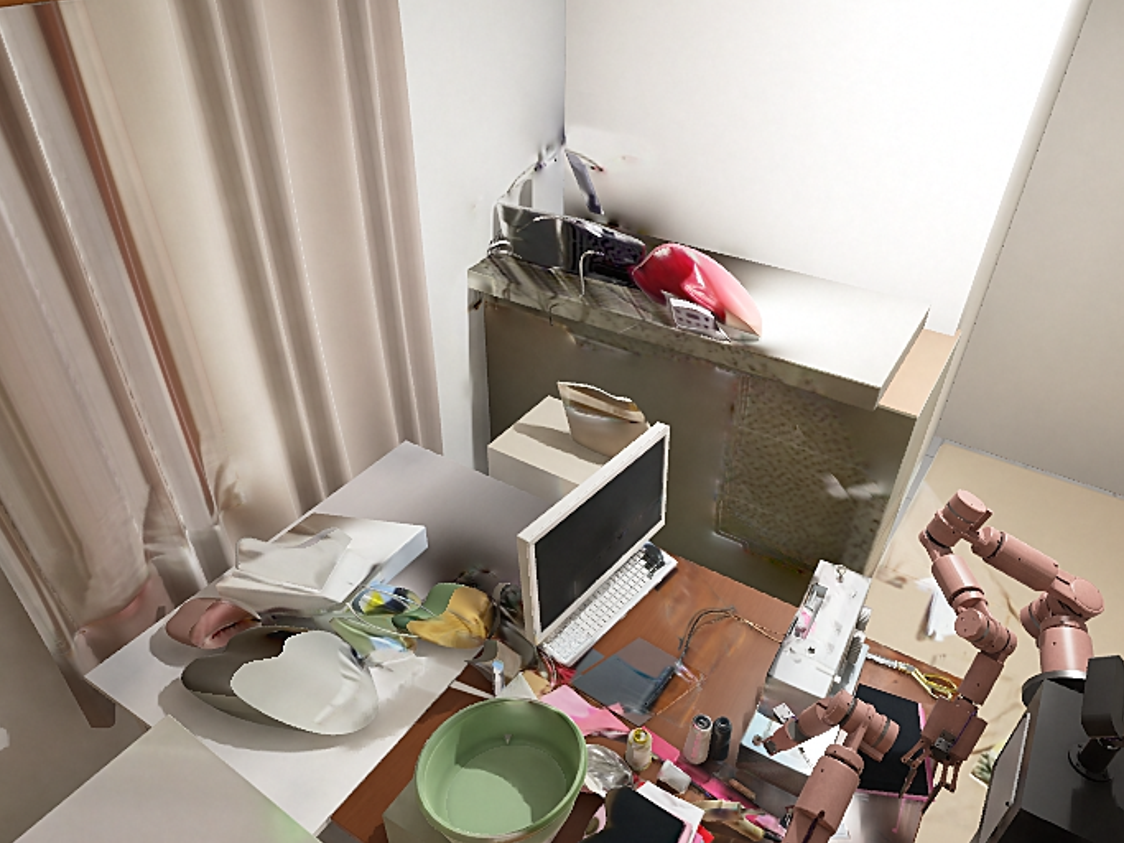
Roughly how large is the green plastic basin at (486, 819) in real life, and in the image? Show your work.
True size ≈ 30.2 cm
Edge pixels: (442, 834), (564, 713)
Size in pixels = √((564 − 442)² + (834 − 713)²) = 172 px
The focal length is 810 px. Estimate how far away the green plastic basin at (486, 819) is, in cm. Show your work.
Depth = focal length × true size ÷ size in pixels = 810 × 30.2 ÷ 172 = 142.2 cm
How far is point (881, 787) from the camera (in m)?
1.68
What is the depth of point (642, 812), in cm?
147.0
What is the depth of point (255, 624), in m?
1.97
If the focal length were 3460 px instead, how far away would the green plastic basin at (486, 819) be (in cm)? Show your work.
Depth = focal length × true size ÷ size in pixels = 3460 × 30.2 ÷ 172 = 607.5 cm
